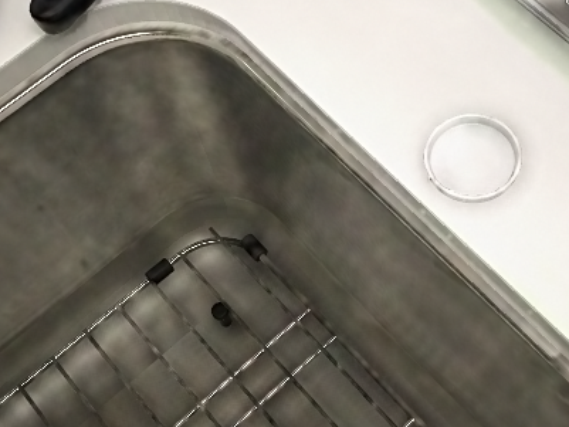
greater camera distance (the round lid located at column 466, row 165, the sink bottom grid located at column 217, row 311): sink bottom grid
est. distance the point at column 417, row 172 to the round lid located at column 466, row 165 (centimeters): 2
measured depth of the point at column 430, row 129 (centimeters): 46
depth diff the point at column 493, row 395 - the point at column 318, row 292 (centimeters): -15
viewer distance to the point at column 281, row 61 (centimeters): 49
